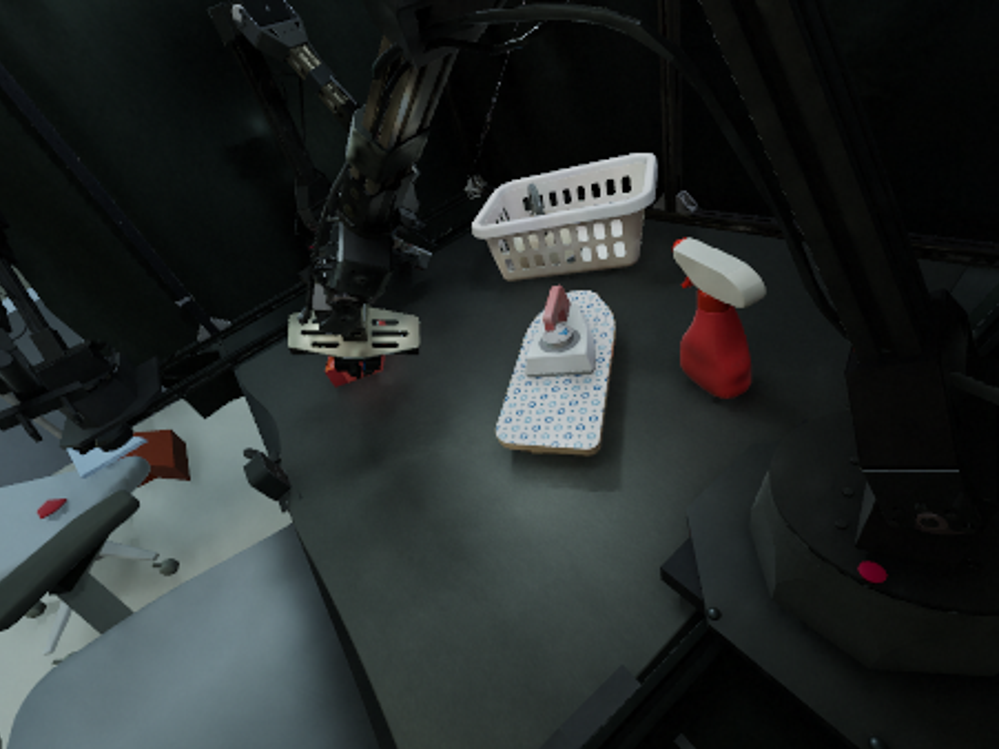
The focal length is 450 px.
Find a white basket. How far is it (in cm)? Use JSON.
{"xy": [623, 238], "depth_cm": 65.1}
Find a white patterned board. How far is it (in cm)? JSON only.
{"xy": [565, 428], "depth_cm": 44.1}
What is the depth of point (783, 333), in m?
0.496
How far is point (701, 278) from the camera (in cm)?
40.5
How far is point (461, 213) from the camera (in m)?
1.119
